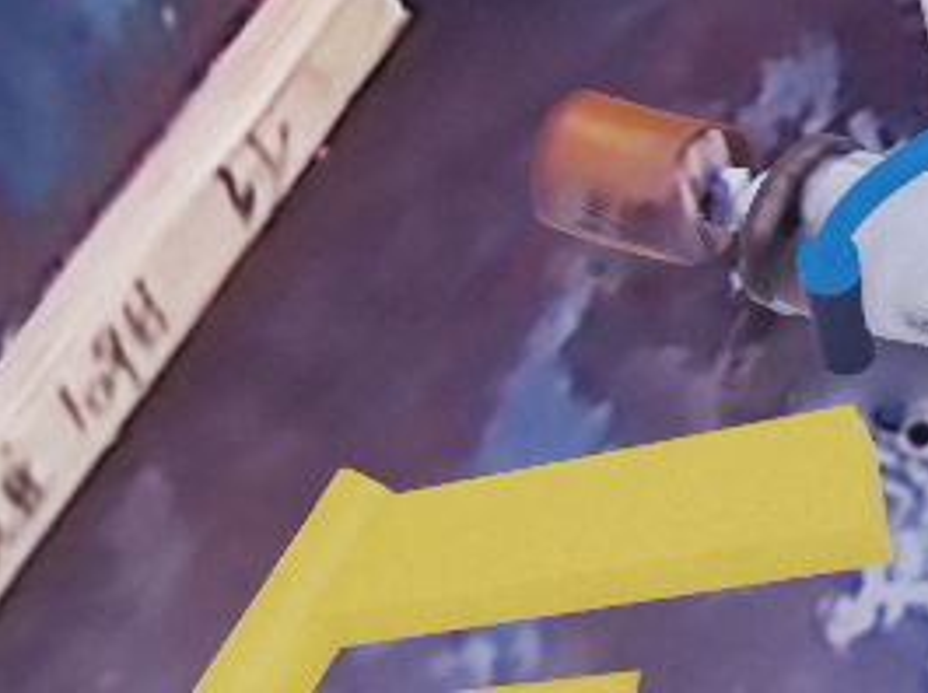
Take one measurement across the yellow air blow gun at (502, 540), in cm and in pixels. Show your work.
Real span ≈ 12.2 cm
Opposite edges: (255, 596), (875, 458)
Span in pixels = √((875 - 255)² + (596 - 458)²) = 635 px
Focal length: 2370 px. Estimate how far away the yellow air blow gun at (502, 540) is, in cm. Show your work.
Distance from the camera = focal length × real span / span in pixels = 2370 × 12.2 / 635 = 45.5 cm
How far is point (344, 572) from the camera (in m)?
0.451
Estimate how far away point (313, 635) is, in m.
0.447
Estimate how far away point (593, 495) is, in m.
0.444
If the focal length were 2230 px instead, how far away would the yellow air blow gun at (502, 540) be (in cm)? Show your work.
Distance from the camera = focal length × real span / span in pixels = 2230 × 12.2 / 635 = 42.8 cm
